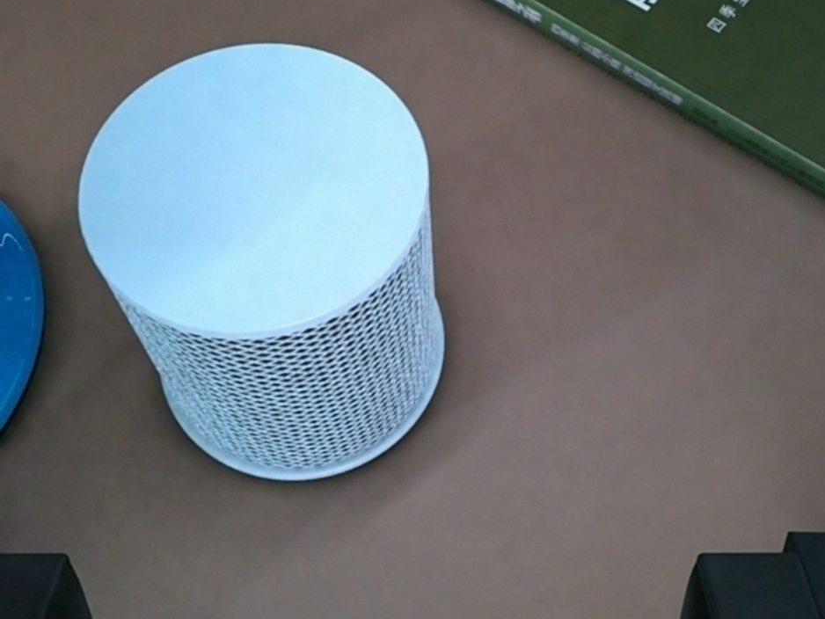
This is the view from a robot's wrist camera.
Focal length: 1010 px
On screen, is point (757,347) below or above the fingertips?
Point (757,347) appears above the fingertips in the 2D image.

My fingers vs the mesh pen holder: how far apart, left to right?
For the fingers to line up with the mesh pen holder, the hand should shift 2.8 cm to the left.

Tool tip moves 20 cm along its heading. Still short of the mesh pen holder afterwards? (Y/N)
N

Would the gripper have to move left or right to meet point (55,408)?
To bring the tool in line with point (55,408), nudge it left.

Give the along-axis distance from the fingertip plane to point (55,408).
Along where the gripper points, the separation between its tips and point (55,408) is 15.2 cm.

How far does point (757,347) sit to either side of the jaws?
The left-right offset of point (757,347) with respect to the end effector is 10.7 cm to the right.

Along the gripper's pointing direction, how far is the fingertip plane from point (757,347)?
In the pointing direction, the distance still to close between the jaws and point (757,347) is 17.2 cm.

